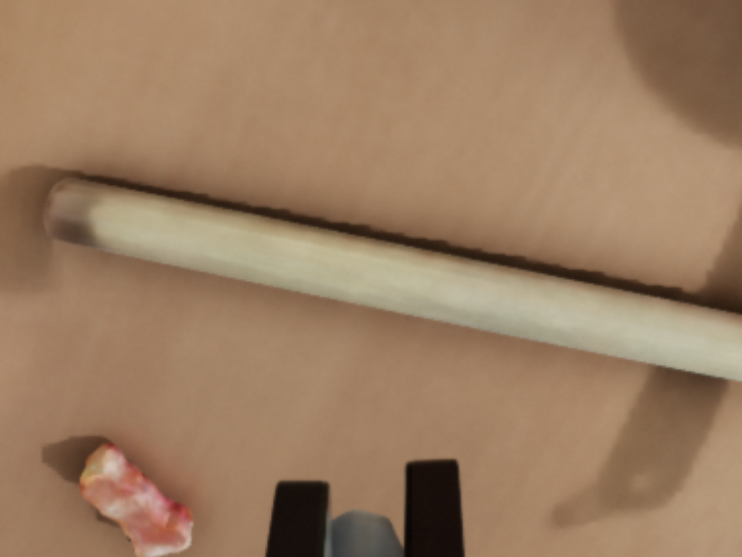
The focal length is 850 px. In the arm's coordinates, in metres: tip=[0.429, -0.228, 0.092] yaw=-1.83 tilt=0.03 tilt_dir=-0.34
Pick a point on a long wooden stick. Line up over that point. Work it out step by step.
Long wooden stick: pixel (317, 268)
Where the gripper would land: (373, 317)
Gap right in the image ≈ -0.009 m
Gap up in the image ≈ 0.016 m
Image right, in the arm's axes = (cos(yaw), sin(yaw)) = (cos(-1.83), sin(-1.83)) = (-0.256, -0.967)
Image up, in the arm's axes = (-sin(yaw), cos(yaw)) = (0.967, -0.256)
Move = gap right · image right + gap up · image up = -0.009 · (-0.256, -0.967) + 0.016 · (0.967, -0.256) = (0.018, 0.005) m
Goal = tip + move = (0.429, -0.228) + (0.018, 0.005) = (0.447, -0.223) m
Distance to move = √(0.018² + 0.005²) = 0.019 m
Lined up already (within 0.02 m)? 0.019 < 0.02, so yes
